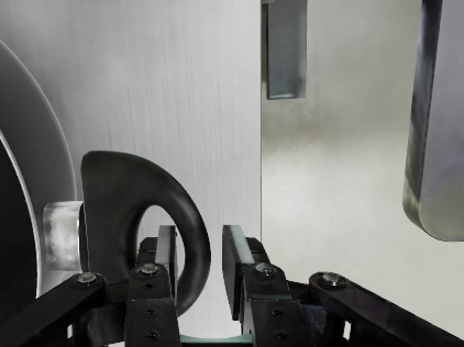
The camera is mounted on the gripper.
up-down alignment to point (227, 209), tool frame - Down by 0.024 metres.
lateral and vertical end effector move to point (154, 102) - Left by 0.023 metres / up by 0.045 metres.
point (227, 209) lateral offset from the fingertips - Right by 0.024 metres.
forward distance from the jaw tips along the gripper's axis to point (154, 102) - 0.111 metres.
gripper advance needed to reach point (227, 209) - 0.109 metres.
